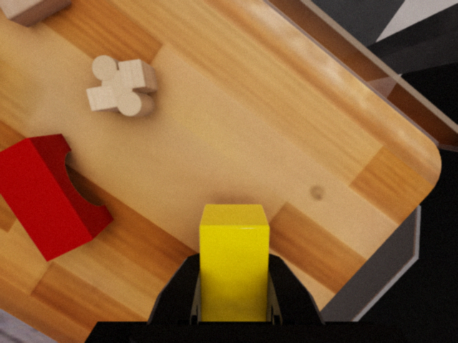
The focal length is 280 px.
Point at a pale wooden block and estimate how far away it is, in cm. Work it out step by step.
Location: (136, 76)
Opposite edges: (119, 110), (126, 60)
Size in the image = √((126 - 119)² + (110 - 60)²) = 50 px
Actual size ≈ 2.3 cm
Depth = focal length × actual size / size in the image = 280 × 2.3 / 50 = 12.9 cm
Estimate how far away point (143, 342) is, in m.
0.082
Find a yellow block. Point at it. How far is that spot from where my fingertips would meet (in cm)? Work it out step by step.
Where the fingertips would meet: at (233, 274), depth ≈ 14.2 cm
Yellow block: at (235, 278), depth ≈ 12.3 cm
Forward = object depth - fingertip depth = 12.3 - 14.2 = -1.9 cm
Right of the fingertips ≈ 0.1 cm
Down from the fingertips ≈ -0.5 cm
Straight-line distance = √(forward² + right² + down²) = √((-1.9)² + 0.1² + (-0.5)²) = 2.0 cm
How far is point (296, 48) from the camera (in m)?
0.156
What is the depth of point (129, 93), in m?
0.136
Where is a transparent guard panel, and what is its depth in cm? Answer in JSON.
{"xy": [333, 22], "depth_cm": 12.9}
